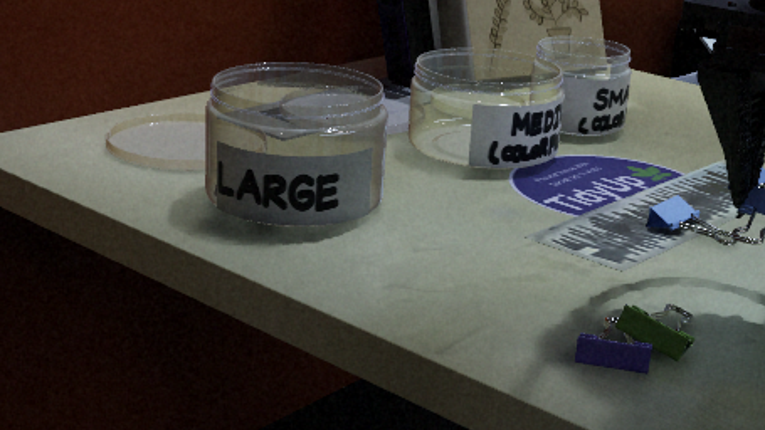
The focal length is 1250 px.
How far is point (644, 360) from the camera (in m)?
0.542
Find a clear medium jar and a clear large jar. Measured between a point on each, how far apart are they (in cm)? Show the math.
Clear medium jar: at (518, 123), depth ≈ 78.4 cm
Clear large jar: at (258, 167), depth ≈ 66.4 cm
Offset across the image ≈ 15.0 cm
Depth offset = 78.4 − 66.4 = 12.0 cm
Straight-line distance = √(offset across the image² + depth offset²) = √(15.0² + 12.0²) = 19.2 cm
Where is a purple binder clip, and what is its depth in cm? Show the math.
Location: (609, 358)
Edge pixels: (578, 337), (651, 349)
Apparent size = √((651 − 578)² + (349 − 337)²) = 74 px
True size ≈ 3.2 cm
Depth = focal length × true size ÷ apparent size = 1250 × 3.2 ÷ 74 = 54.1 cm
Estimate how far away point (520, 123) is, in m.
0.785
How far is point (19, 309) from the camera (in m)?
0.849
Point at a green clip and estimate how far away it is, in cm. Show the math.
Location: (638, 321)
Edge pixels: (625, 305), (693, 342)
Apparent size = √((693 − 625)² + (342 − 305)²) = 77 px
True size ≈ 3.4 cm
Depth = focal length × true size ÷ apparent size = 1250 × 3.4 ÷ 77 = 55.2 cm
